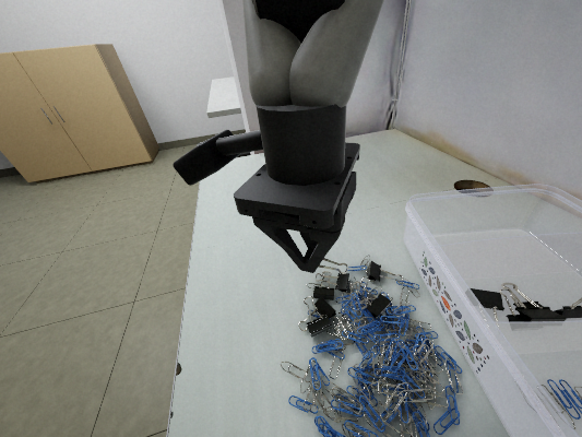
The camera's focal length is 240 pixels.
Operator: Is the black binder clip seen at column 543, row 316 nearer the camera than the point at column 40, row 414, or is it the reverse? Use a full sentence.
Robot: Comparing the black binder clip seen at column 543, row 316 and the point at column 40, row 414, the smaller distance from the camera belongs to the black binder clip seen at column 543, row 316.
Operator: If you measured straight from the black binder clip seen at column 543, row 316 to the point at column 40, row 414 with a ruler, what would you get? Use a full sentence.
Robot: The direct distance between the black binder clip seen at column 543, row 316 and the point at column 40, row 414 works out to 58.2 inches.
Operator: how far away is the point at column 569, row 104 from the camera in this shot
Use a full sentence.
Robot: The z-distance from the camera to the point at column 569, row 104 is 13.5 inches.
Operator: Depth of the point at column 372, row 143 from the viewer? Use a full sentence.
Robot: Seen from the camera, the point at column 372, row 143 lies at a depth of 26.7 inches.
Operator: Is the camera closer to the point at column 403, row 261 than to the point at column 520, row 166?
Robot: Yes
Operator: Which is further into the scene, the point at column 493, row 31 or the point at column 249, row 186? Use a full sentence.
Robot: Out of the point at column 493, row 31 and the point at column 249, row 186, the one further from the camera is the point at column 493, row 31.
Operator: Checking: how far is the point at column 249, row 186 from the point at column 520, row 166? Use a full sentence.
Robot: Measured in 3D, the distance from the point at column 249, row 186 to the point at column 520, row 166 is 20.9 inches.
